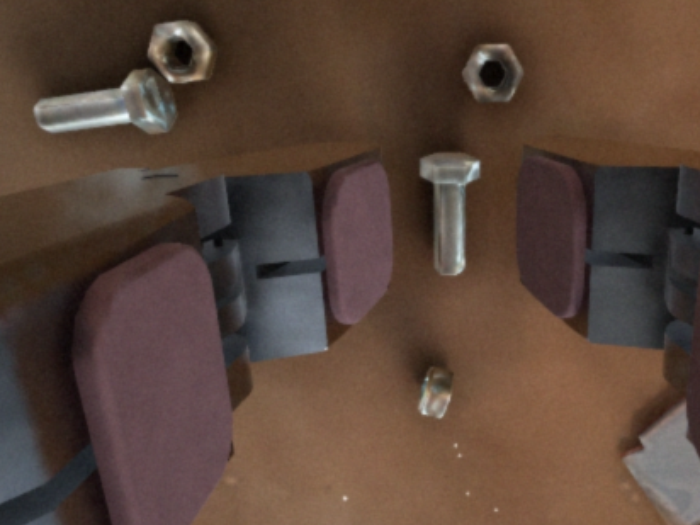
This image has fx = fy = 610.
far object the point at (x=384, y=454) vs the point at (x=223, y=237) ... The point at (x=384, y=454)
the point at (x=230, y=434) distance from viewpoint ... 8.0 centimeters
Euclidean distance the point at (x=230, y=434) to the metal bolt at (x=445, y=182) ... 8.6 centimeters
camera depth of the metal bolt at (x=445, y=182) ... 14.5 centimeters
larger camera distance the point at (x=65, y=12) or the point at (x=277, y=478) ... The point at (x=277, y=478)
